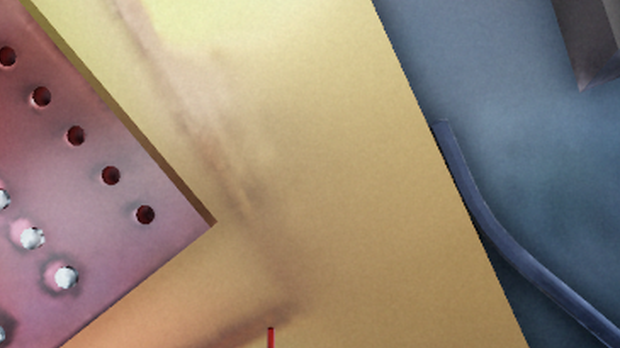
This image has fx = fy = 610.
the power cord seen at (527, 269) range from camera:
21.6cm
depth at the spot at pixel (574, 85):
21.9cm
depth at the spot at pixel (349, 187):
21.3cm
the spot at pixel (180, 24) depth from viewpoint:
20.9cm
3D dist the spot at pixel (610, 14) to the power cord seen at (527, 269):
8.4cm
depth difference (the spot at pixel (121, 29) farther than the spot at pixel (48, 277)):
3.4cm
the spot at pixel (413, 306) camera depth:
21.5cm
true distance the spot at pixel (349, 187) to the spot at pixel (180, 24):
8.0cm
